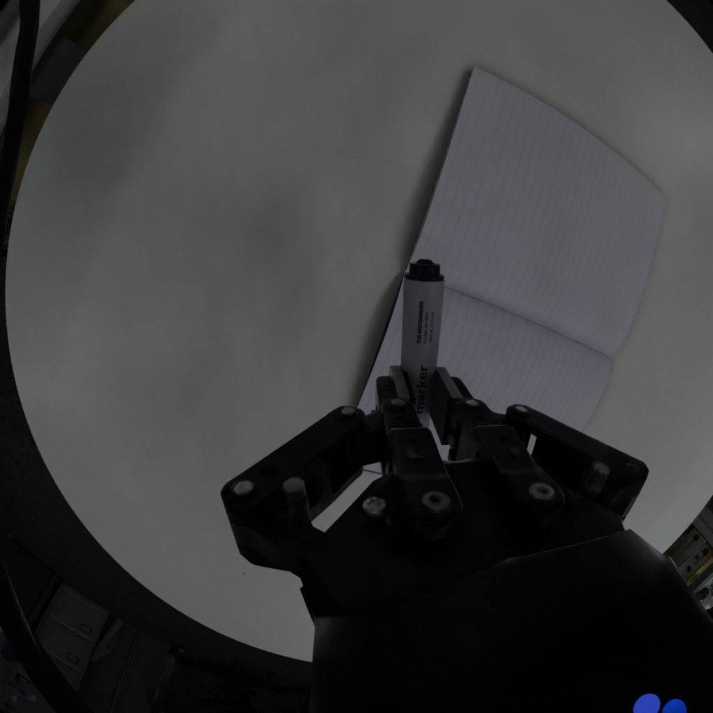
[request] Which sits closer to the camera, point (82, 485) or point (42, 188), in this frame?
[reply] point (42, 188)
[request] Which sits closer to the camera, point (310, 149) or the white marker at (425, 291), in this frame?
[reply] white marker at (425, 291)
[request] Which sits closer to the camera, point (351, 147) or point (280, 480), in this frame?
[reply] point (280, 480)
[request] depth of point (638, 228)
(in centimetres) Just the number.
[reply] 22.6
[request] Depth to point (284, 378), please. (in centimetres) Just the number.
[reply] 27.3
